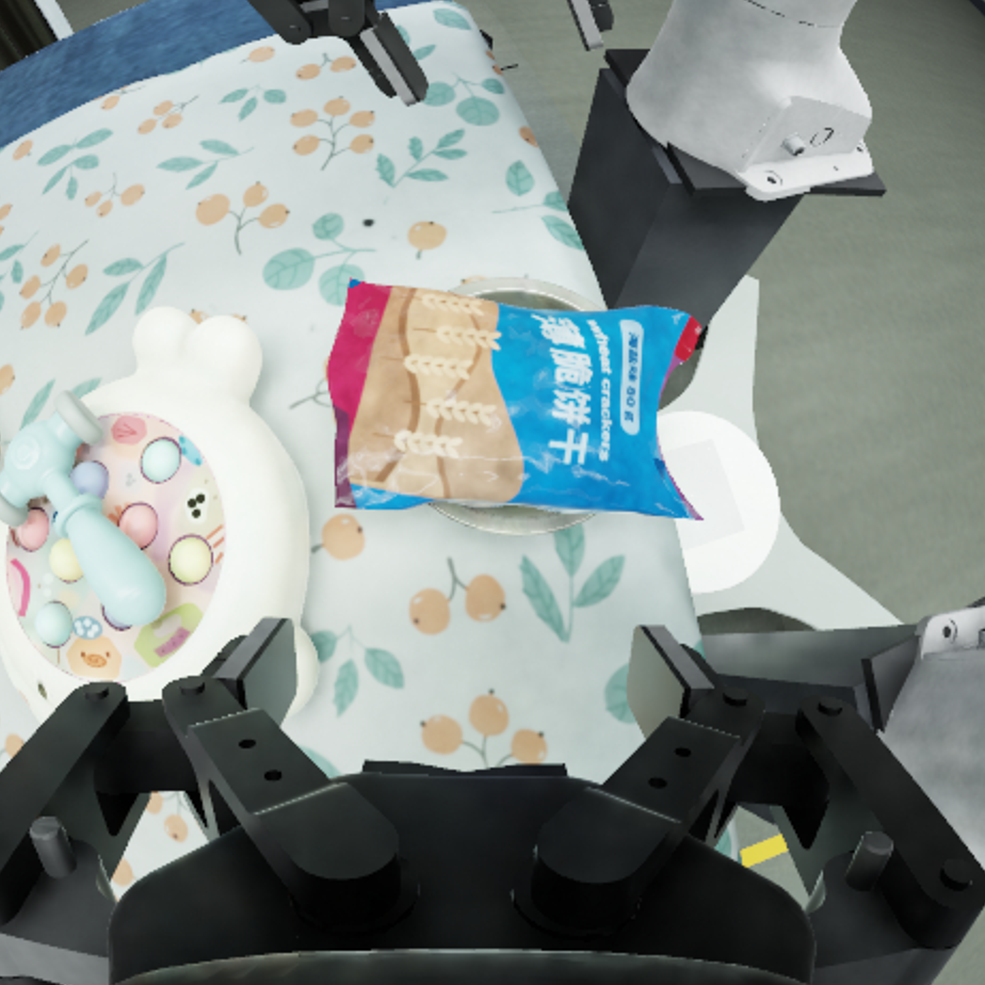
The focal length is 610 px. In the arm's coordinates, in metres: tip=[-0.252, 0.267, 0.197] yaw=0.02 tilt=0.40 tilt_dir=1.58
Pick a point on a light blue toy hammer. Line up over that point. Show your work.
Light blue toy hammer: pixel (54, 438)
Where the gripper would land: (459, 643)
Offset right in the image ≈ -0.201 m
Offset up in the image ≈ 0.089 m
Image right, in the arm's axes = (cos(yaw), sin(yaw)) = (cos(0.02), sin(0.02)) = (1.000, 0.020)
Image up, in the arm's axes = (-sin(yaw), cos(yaw)) = (-0.020, 1.000)
Move = offset right · image right + offset up · image up = -0.201 · (1.000, 0.020) + 0.089 · (-0.020, 1.000) = (-0.203, 0.085) m
Target = tip + move = (-0.252, 0.267) + (-0.203, 0.085) = (-0.455, 0.352) m
Length of the move = √((-0.203)² + 0.085²) = 0.220 m
Already lined up (within 0.02 m)? 0.220 ≥ 0.02, so no
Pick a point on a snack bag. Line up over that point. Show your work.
Snack bag: pixel (540, 440)
Where the gripper would land: (459, 643)
Offset right in the image ≈ 0.032 m
Offset up in the image ≈ 0.083 m
Image right, in the arm's axes = (cos(yaw), sin(yaw)) = (cos(0.02), sin(0.02)) = (1.000, 0.020)
Image up, in the arm's axes = (-sin(yaw), cos(yaw)) = (-0.020, 1.000)
Move = offset right · image right + offset up · image up = 0.032 · (1.000, 0.020) + 0.083 · (-0.020, 1.000) = (0.030, 0.084) m
Target = tip + move = (-0.252, 0.267) + (0.030, 0.084) = (-0.222, 0.351) m
Length of the move = √(0.030² + 0.084²) = 0.089 m
Already lined up (within 0.02 m)? 0.089 ≥ 0.02, so no
